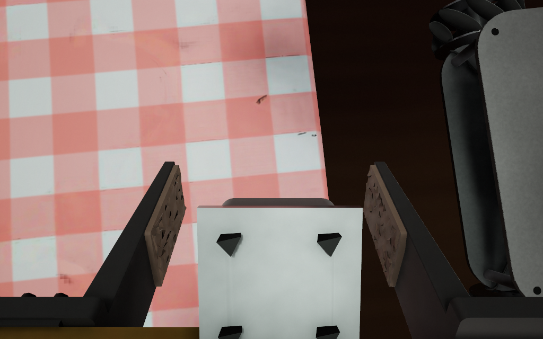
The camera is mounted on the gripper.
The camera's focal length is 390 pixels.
**Question:** Is the point at <302, 321> nearer the camera than the point at <161, 234>, or is it the reverse?
**Answer:** Measured from the camera, the closer of the point at <302, 321> and the point at <161, 234> is the point at <302, 321>.

**Question:** Is the point at <150, 290> nearer the camera than the point at <119, 264>, or is it the reverse?
**Answer:** Measured from the camera, the closer of the point at <150, 290> and the point at <119, 264> is the point at <119, 264>.

**Question:** Is the point at <150, 251> nearer the camera than the point at <216, 234>, or is it the reverse?
**Answer:** Measured from the camera, the closer of the point at <150, 251> and the point at <216, 234> is the point at <216, 234>.

**Question:** Depth to the point at <313, 303>, please. A rough figure will do.
**Answer:** The point at <313, 303> sits 7cm from the camera.

**Question:** Taking depth into account, what's the distance between the point at <150, 251> and the point at <302, 321>? A rough figure will do.
**Answer:** As the crow flies, the point at <150, 251> to the point at <302, 321> is 8cm.

